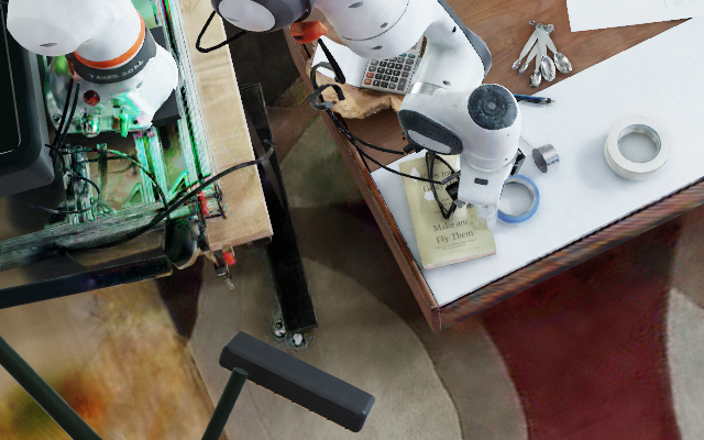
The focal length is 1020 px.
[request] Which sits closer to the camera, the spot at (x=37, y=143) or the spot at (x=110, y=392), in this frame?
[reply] the spot at (x=37, y=143)
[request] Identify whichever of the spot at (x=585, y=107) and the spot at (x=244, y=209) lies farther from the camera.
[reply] the spot at (x=585, y=107)
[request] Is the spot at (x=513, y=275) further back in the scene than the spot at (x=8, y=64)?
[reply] yes
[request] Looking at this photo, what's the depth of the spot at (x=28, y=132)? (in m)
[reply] 1.51 m
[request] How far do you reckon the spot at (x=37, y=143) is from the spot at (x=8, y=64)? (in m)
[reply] 0.14 m
